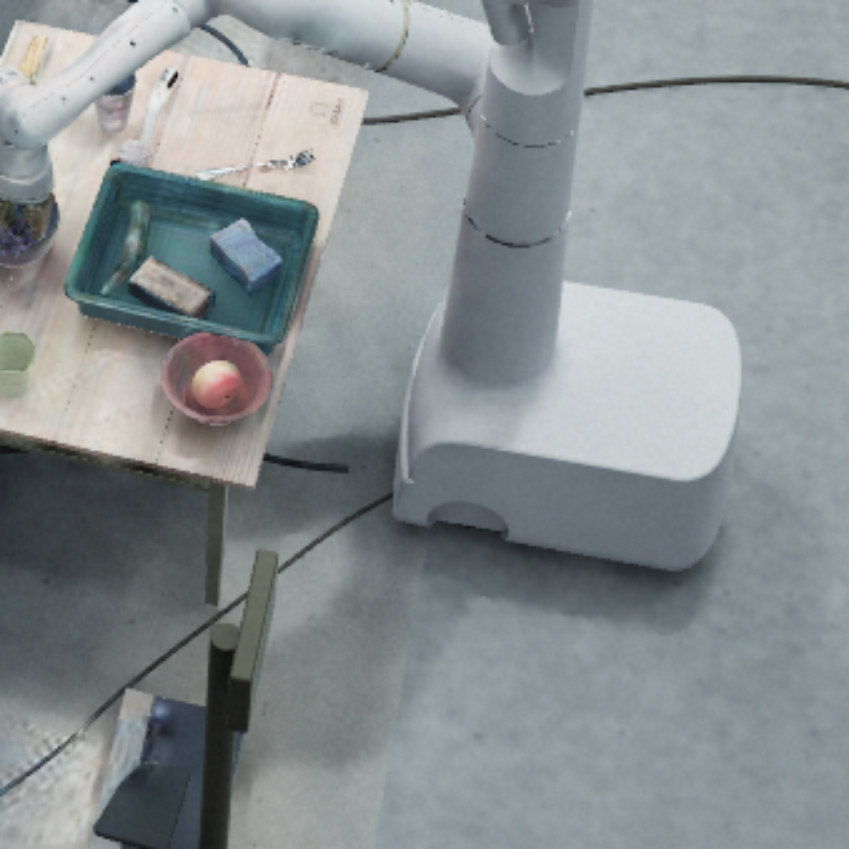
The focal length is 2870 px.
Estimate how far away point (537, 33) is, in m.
3.89
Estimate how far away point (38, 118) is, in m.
4.04
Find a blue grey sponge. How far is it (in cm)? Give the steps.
Pixel: (259, 266)
Opposite edges: (221, 230), (270, 283)
Span in the image = sqrt((270 - 221)^2 + (283 - 230)^2) = 72 px
Physical span ≈ 11.5 cm
Distance from the camera = focal length * physical span / span in the image = 2870 * 11.5 / 72 = 458.4 cm
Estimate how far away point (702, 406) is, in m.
4.45
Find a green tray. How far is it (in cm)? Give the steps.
Pixel: (184, 236)
Opposite edges: (83, 234), (302, 282)
Span in the image = sqrt((302 - 83)^2 + (282 - 234)^2) = 224 px
Physical span ≈ 34.3 cm
Distance from the camera = focal length * physical span / span in the image = 2870 * 34.3 / 224 = 439.5 cm
